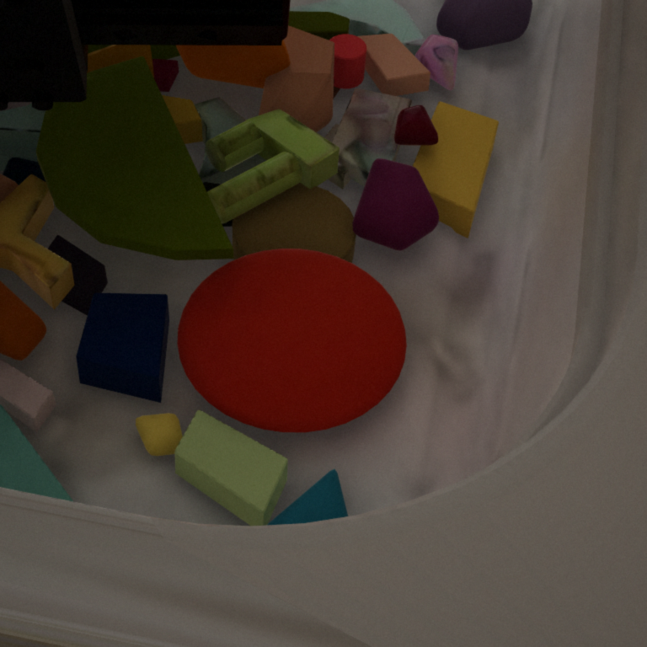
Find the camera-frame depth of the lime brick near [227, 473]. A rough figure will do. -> roughly 23 cm
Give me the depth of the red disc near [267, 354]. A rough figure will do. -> roughly 24 cm
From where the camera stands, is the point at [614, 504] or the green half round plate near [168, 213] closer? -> the point at [614, 504]
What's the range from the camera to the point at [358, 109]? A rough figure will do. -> roughly 30 cm
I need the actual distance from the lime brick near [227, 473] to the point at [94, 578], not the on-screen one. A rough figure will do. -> roughly 10 cm
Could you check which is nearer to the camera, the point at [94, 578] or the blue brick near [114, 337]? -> the point at [94, 578]
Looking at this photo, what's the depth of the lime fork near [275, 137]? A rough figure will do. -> roughly 28 cm
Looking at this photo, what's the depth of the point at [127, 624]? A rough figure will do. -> roughly 13 cm
